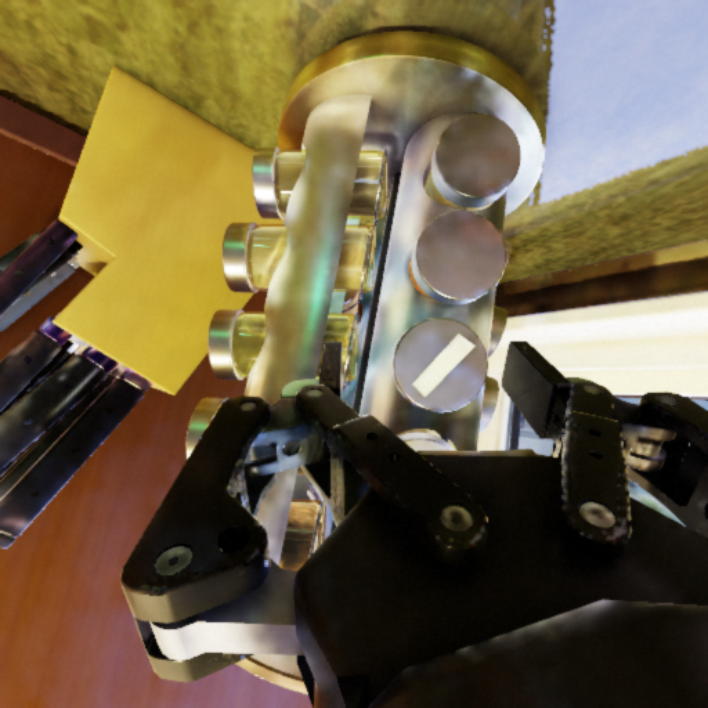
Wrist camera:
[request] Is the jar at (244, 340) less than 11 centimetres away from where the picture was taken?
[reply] nope
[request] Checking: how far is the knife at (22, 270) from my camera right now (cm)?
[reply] It's about 24.5 centimetres away.
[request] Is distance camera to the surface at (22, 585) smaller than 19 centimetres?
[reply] nope
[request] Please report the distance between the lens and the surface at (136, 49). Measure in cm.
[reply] It's 26.2 centimetres away.
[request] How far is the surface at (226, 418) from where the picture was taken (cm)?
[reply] 10.4 centimetres or so.
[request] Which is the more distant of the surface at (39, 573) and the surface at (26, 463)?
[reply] The surface at (39, 573) is the farther one.
